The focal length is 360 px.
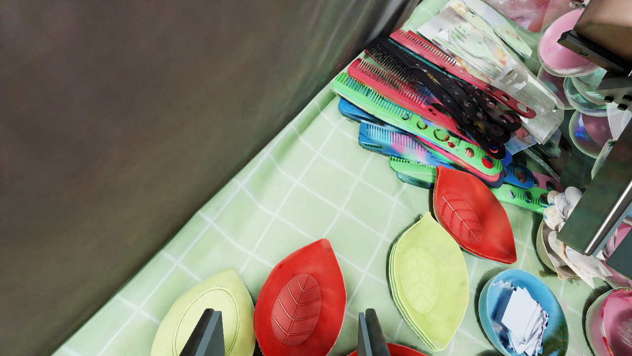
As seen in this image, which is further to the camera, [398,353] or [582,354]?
[582,354]

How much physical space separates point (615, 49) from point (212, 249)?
29.4 cm

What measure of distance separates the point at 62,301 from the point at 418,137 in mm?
343

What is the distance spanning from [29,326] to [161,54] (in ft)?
0.593

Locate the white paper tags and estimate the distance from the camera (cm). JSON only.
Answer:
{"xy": [526, 335], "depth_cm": 31.7}

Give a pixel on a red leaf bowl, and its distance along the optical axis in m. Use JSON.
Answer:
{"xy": [290, 326], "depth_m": 0.301}

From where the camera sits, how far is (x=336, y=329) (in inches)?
11.50

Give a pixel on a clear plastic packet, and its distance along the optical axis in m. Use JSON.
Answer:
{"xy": [477, 49], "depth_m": 0.454}

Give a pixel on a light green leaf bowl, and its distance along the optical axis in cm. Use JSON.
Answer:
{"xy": [416, 275], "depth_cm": 33.7}

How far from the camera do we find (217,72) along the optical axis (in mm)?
194

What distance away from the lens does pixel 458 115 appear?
0.410m

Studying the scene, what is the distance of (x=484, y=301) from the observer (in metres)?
0.325

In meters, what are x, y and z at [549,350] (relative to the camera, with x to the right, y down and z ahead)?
(0.215, 0.158, 0.330)

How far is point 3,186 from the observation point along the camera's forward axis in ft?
0.402

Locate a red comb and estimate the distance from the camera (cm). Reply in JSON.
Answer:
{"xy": [447, 124], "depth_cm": 40.8}

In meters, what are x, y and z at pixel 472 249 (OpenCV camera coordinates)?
(0.149, 0.068, 0.342)

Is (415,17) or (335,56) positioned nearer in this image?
(335,56)

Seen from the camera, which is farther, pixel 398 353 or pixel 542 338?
pixel 542 338

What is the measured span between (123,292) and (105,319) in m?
0.020

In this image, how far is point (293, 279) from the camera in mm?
318

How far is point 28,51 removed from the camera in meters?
0.099

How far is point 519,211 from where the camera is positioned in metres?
0.411
